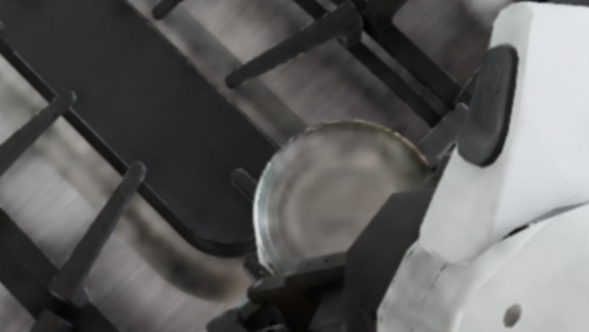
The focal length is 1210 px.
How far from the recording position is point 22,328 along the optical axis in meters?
0.659

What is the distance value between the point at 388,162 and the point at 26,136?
0.712 ft

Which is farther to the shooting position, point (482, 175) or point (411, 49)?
point (411, 49)

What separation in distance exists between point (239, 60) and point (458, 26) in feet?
0.417

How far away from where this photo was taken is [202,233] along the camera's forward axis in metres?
0.638

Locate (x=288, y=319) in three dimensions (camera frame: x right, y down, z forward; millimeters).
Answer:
(-2, 56, 438)

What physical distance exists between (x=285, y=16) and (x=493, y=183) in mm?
431

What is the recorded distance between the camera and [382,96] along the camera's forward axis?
69.3 centimetres

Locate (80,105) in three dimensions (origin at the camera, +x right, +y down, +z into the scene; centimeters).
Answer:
(-11.6, -3.3, 65.7)

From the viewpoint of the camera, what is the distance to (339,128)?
48.0 centimetres

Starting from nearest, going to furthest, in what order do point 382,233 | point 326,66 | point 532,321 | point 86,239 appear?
point 532,321
point 382,233
point 86,239
point 326,66

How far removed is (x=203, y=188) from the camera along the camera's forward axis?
2.114ft

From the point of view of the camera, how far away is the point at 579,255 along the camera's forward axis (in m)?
0.261

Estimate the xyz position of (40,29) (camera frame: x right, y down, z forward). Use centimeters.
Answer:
(-14.0, -7.5, 66.9)

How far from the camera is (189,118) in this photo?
25.78 inches

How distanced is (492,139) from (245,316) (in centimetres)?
17.1

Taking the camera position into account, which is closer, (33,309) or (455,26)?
(33,309)

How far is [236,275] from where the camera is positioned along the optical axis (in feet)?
2.159

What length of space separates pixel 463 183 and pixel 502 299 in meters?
0.046

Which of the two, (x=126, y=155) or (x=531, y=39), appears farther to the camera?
(x=126, y=155)

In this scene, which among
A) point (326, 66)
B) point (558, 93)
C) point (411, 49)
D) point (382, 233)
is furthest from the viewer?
point (326, 66)

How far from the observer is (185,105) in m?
0.657

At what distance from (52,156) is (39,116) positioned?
75 mm
